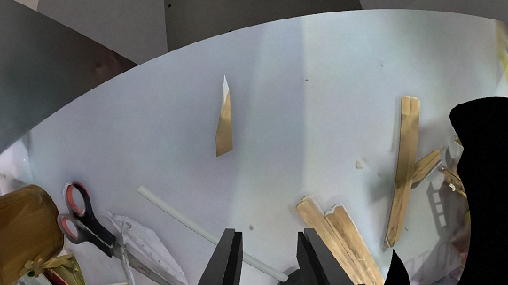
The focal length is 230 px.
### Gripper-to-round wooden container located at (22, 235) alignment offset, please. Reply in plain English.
The offset is 229 millimetres left and 38 millimetres down.

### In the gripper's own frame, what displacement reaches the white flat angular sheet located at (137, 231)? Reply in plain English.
The fingertips will meet the white flat angular sheet located at (137, 231) after a gripper-frame move of 117 millimetres left, 41 millimetres down and 94 millimetres forward.

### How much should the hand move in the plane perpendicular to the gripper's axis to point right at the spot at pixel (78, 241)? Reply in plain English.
It needs 196 millimetres left and 58 millimetres down.

